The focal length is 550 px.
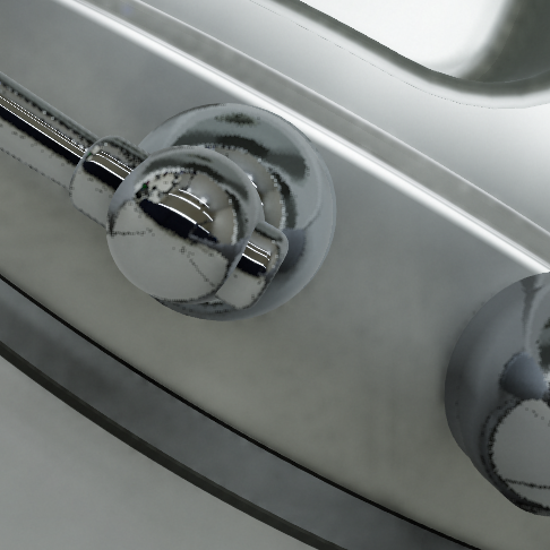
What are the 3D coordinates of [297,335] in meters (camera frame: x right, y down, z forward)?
(0.006, 0.017, 0.152)

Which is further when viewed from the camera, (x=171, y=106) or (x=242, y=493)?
(x=242, y=493)

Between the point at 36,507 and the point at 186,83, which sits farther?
the point at 186,83

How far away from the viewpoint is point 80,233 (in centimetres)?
15.1

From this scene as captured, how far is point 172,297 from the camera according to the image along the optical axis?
0.09m

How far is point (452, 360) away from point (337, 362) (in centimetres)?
3.1

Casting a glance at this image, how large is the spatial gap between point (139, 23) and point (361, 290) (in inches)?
3.83

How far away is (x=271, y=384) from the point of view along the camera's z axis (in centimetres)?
15.5

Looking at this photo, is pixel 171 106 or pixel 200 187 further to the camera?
pixel 171 106

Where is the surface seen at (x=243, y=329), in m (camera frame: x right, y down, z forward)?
(-0.008, 0.015, 0.153)

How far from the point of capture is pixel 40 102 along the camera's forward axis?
87mm

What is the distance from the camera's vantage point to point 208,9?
14.7cm

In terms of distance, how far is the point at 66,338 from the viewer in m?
0.16

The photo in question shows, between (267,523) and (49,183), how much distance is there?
123 millimetres

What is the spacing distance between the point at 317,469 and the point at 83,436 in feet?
0.22

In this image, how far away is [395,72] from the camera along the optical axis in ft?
0.48

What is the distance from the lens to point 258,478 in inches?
6.44

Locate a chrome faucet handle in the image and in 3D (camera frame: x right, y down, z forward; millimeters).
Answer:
(250, 243), at (-4, -5, 85)
